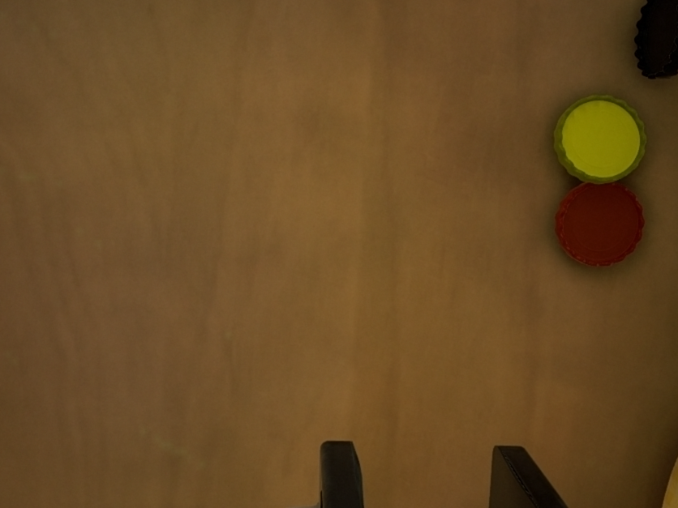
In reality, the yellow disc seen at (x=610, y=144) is 3.2cm wide.
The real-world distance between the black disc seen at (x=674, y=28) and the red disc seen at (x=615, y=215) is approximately 6.6cm.
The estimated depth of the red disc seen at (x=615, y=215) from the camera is 26.9cm.
